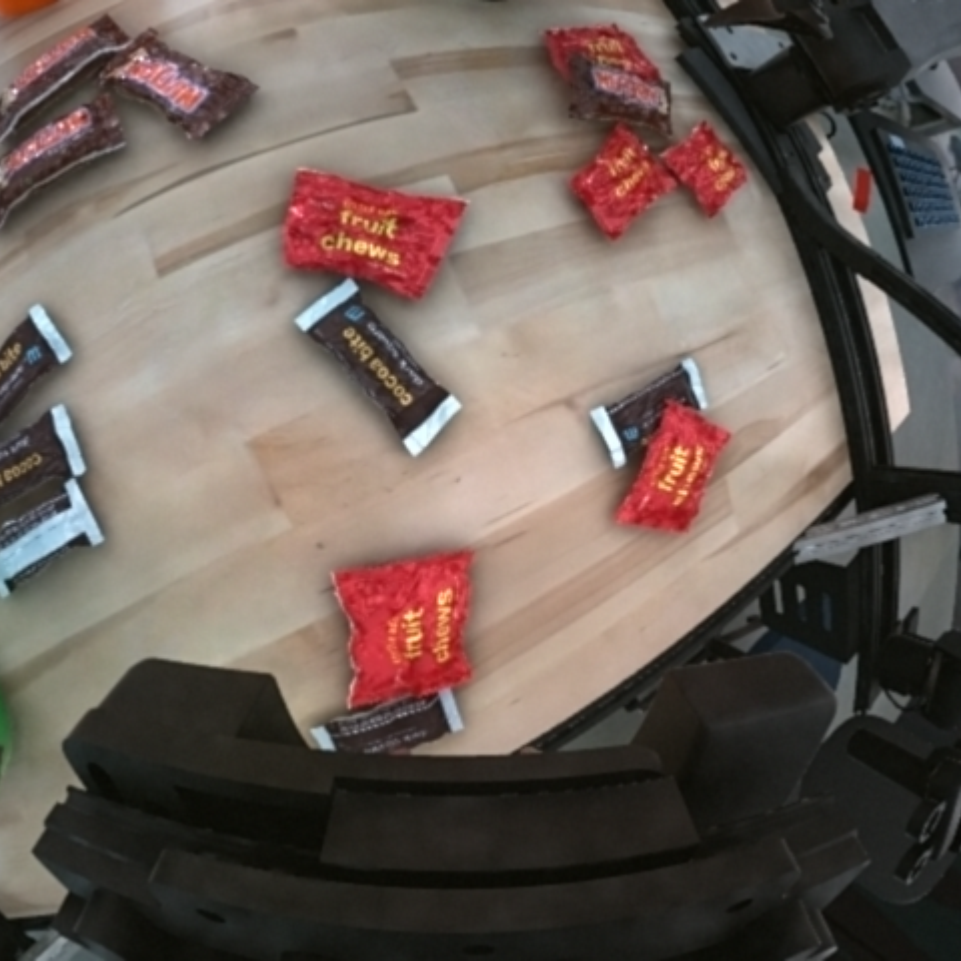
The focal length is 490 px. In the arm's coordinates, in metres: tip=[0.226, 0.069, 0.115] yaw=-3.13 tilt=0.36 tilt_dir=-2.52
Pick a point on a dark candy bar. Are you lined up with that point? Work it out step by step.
Dark candy bar: at (437, 721)
Spot straight below the gripper: (411, 656)
Gap right in the picture ≈ 0.013 m
Gap up in the picture ≈ -0.043 m
Picture right, in the arm's axes = (cos(yaw), sin(yaw)) = (cos(-3.13), sin(-3.13)) = (-1.000, -0.012)
Picture up, in the arm's axes = (-sin(yaw), cos(yaw)) = (0.012, -1.000)
Move = gap right × picture right + gap up × picture up = 0.013 × (-1.000, -0.012) + (-0.043) × (0.012, -1.000) = (-0.014, 0.043) m
Goal = tip + move = (0.226, 0.069) + (-0.014, 0.043) = (0.212, 0.112) m
Distance to move = √((-0.014)² + 0.043²) = 0.045 m
Lined up (within 0.02 m)? 0.045 ≥ 0.02, so no
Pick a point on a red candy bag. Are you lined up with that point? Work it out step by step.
Red candy bag: at (655, 503)
Spot straight below the gripper: (411, 656)
Gap right in the picture ≈ 0.140 m
Gap up in the picture ≈ 0.065 m
Picture right, in the arm's axes = (cos(yaw), sin(yaw)) = (cos(-3.13), sin(-3.13)) = (-1.000, -0.012)
Picture up, in the arm's axes = (-sin(yaw), cos(yaw)) = (0.012, -1.000)
Move = gap right × picture right + gap up × picture up = 0.140 × (-1.000, -0.012) + 0.065 × (0.012, -1.000) = (-0.139, -0.067) m
Goal = tip + move = (0.226, 0.069) + (-0.139, -0.067) = (0.087, 0.002) m
Distance to move = √((-0.139)² + (-0.067)²) = 0.154 m
Lined up (within 0.02 m)? 0.154 ≥ 0.02, so no
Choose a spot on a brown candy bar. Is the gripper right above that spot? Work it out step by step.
Brown candy bar: at (163, 85)
Spot straight below the gripper: (411, 656)
Gap right in the picture ≈ -0.130 m
Gap up in the picture ≈ 0.289 m
Picture right, in the arm's axes = (cos(yaw), sin(yaw)) = (cos(-3.13), sin(-3.13)) = (-1.000, -0.012)
Picture up, in the arm's axes = (-sin(yaw), cos(yaw)) = (0.012, -1.000)
Move = gap right × picture right + gap up × picture up = -0.130 × (-1.000, -0.012) + 0.289 × (0.012, -1.000) = (0.133, -0.287) m
Goal = tip + move = (0.226, 0.069) + (0.133, -0.287) = (0.359, -0.218) m
Distance to move = √(0.133² + (-0.287)²) = 0.316 m
Lined up (within 0.02 m)? 0.316 ≥ 0.02, so no
